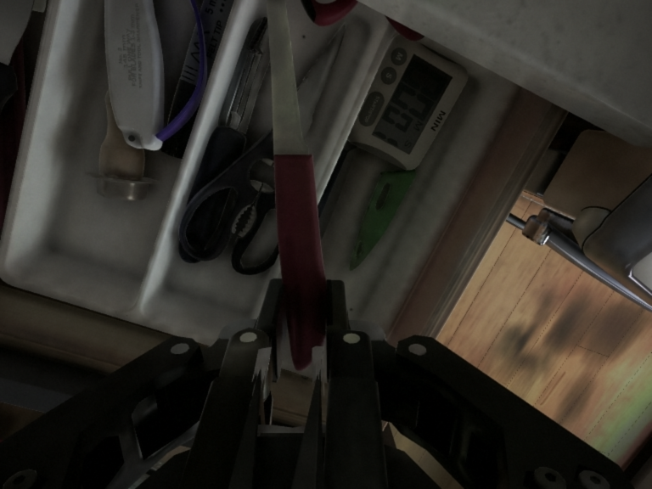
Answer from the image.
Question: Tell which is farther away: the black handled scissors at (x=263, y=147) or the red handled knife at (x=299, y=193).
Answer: the black handled scissors

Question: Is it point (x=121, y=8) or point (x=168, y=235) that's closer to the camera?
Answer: point (x=121, y=8)

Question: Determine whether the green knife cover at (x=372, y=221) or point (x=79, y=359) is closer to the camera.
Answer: point (x=79, y=359)

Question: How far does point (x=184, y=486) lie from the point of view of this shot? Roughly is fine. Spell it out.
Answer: seven centimetres

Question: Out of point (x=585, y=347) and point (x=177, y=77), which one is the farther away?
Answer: point (x=585, y=347)

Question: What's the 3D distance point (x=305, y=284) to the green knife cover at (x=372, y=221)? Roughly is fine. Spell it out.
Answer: twenty centimetres

